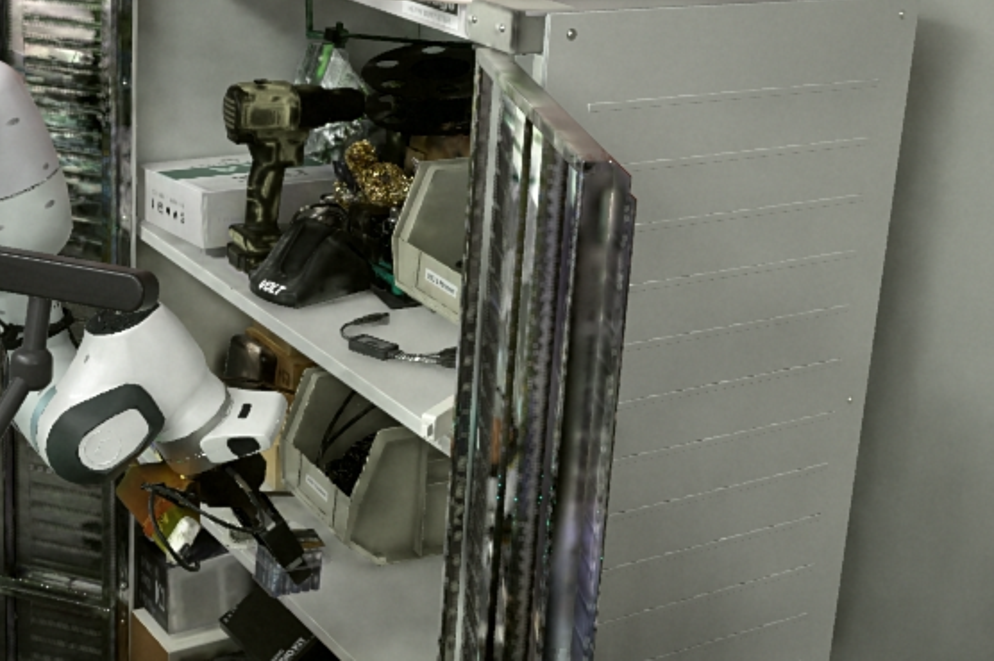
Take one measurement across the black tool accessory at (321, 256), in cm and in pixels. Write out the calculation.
Actual size ≈ 13.8 cm
Edges: (248, 276), (362, 246)
Size in the image = sqrt((362 - 248)^2 + (276 - 246)^2) = 118 px
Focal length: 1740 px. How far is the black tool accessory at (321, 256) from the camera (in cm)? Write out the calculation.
Distance from the camera = focal length * actual size / size in the image = 1740 * 13.8 / 118 = 203.5 cm
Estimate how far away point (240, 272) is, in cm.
209.8
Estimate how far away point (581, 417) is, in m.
1.156
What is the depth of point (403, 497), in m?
2.079
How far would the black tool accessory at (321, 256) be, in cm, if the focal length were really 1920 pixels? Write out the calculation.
Distance from the camera = focal length * actual size / size in the image = 1920 * 13.8 / 118 = 224.5 cm
